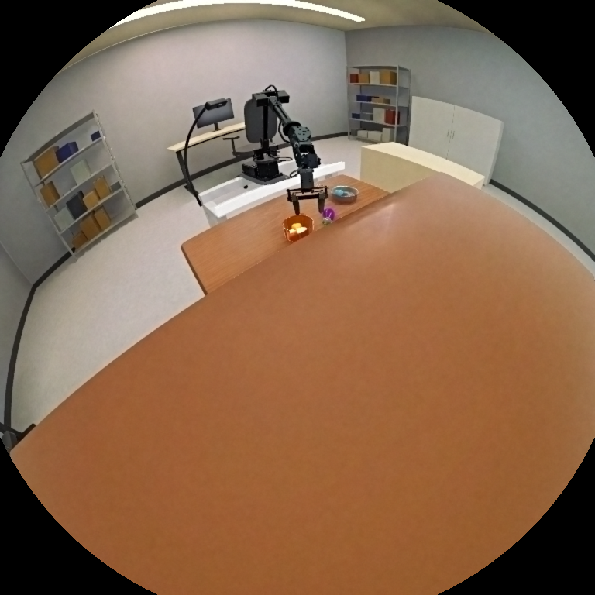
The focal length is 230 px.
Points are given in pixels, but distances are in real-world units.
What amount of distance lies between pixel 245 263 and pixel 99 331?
170.1cm

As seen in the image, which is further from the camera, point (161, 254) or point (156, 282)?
point (161, 254)

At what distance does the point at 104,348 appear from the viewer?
122.8 cm

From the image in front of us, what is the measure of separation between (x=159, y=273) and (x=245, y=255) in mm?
1518

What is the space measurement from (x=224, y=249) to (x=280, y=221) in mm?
194

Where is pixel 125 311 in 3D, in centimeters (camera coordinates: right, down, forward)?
(-137.5, 10.8, 144.2)

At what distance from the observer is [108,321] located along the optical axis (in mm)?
1393

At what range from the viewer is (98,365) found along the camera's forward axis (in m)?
1.14

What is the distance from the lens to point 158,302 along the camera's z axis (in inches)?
57.47

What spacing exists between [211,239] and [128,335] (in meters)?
1.22

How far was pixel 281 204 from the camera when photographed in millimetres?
748

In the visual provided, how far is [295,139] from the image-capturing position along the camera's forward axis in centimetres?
44.2

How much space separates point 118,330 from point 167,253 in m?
0.85

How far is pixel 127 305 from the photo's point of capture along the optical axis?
1.48 m

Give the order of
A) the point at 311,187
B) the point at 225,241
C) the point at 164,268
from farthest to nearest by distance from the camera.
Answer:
1. the point at 164,268
2. the point at 225,241
3. the point at 311,187

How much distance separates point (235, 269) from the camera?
1.800 feet

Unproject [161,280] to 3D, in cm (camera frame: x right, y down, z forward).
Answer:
(-110.4, -13.5, 161.1)

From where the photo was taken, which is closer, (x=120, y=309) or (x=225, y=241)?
(x=225, y=241)

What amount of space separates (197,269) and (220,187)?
0.49 m

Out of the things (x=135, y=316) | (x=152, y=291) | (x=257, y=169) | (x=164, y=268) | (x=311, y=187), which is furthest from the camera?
(x=164, y=268)

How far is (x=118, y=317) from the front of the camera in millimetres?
1407

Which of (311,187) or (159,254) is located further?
(159,254)

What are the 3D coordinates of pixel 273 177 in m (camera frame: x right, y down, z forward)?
(-0.092, -0.470, 0.795)
